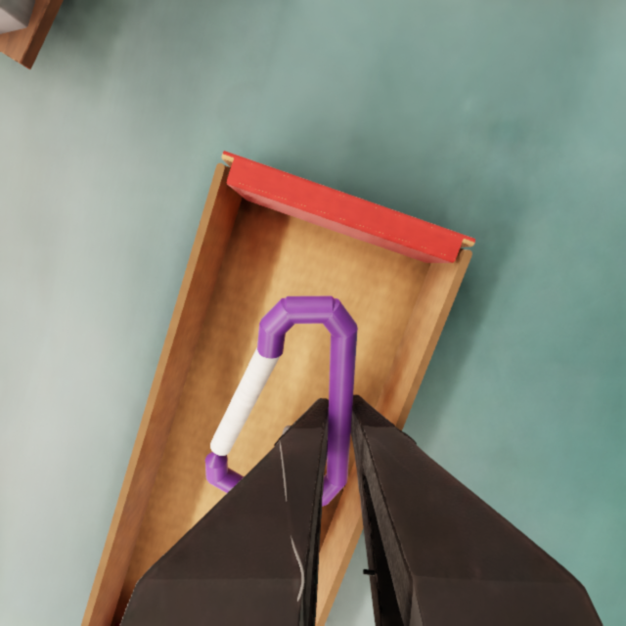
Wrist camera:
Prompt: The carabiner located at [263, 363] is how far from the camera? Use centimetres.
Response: I'd say 11.2 cm.

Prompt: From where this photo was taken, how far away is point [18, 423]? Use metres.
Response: About 0.171 m.

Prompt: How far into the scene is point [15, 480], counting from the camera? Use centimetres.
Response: It's roughly 17.5 cm from the lens.

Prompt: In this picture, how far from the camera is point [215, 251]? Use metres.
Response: 0.142 m from the camera.

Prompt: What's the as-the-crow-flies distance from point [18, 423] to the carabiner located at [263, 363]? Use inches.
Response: Roughly 4.9 in in a straight line.

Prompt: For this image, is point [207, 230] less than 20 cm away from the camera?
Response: yes

